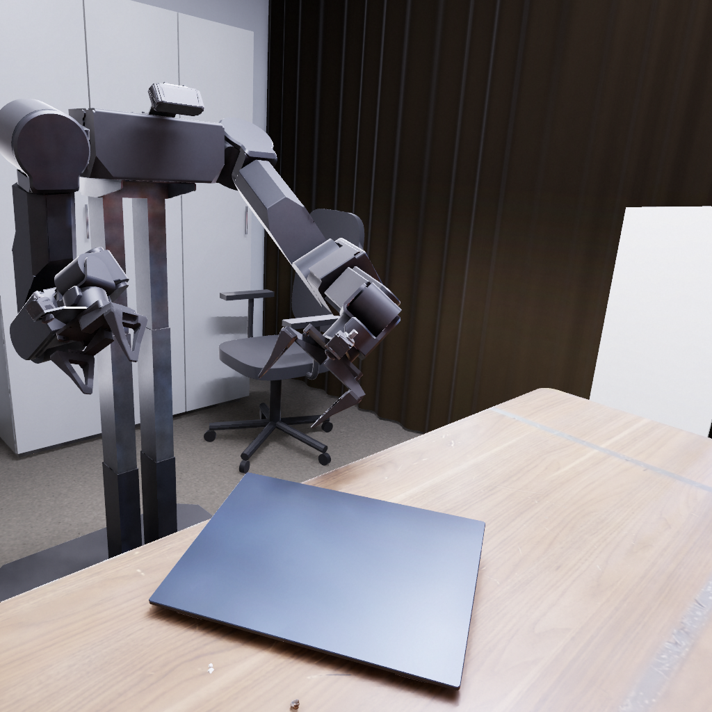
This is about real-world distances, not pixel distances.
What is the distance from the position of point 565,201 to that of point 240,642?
2.24m

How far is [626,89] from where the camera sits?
2.15 metres

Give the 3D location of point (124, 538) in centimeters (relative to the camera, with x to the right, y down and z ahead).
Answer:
(-54.5, 43.1, 141.1)

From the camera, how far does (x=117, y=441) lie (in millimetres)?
1338

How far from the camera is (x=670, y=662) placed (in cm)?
55.8

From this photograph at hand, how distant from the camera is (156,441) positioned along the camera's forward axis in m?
1.41

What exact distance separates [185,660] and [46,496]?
2127mm

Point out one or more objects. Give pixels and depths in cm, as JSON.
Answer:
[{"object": "closed laptop", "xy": [271, 567], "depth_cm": 61.2}]

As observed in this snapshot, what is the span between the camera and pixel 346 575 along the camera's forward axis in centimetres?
60.5

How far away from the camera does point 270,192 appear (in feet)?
3.88

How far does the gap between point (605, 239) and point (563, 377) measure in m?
0.58

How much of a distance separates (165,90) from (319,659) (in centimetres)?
93.0

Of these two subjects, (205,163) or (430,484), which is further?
(205,163)

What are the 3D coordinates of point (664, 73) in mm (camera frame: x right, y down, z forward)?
(1062, -973, 2059)

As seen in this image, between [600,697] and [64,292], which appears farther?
[64,292]

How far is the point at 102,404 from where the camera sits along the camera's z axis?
1.35 meters

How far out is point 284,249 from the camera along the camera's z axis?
1.18 metres

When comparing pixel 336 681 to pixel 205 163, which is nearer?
pixel 336 681
